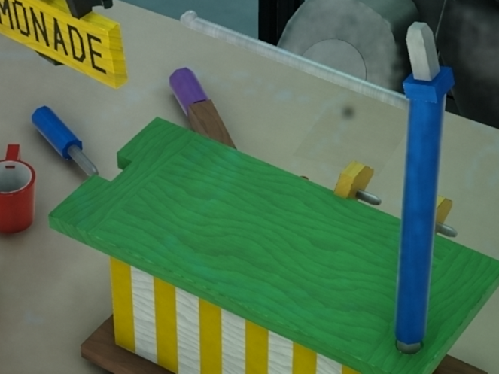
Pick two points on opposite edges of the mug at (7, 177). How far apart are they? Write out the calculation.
True span ≈ 4.4 cm
Endpoints: (7, 148), (7, 233)
Span in the image = 233 - 148 = 85 px
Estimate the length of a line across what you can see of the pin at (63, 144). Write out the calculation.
True span ≈ 1.3 cm
Endpoints: (57, 151), (75, 134)
Span in the image = sqrt((75 - 57)^2 + (151 - 134)^2) = 25 px
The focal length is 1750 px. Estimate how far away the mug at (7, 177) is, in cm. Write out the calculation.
Depth = focal length * true span / span in the image = 1750 * 4.4 / 85 = 90.6 cm
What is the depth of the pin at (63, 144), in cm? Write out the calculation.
Depth = focal length * true span / span in the image = 1750 * 1.3 / 25 = 91.0 cm
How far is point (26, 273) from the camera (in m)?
0.851
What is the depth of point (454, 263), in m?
0.741
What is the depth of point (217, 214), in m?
0.765
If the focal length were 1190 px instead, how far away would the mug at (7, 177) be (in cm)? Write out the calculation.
Depth = focal length * true span / span in the image = 1190 * 4.4 / 85 = 61.6 cm
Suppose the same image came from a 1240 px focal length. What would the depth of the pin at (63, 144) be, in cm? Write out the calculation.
Depth = focal length * true span / span in the image = 1240 * 1.3 / 25 = 64.5 cm
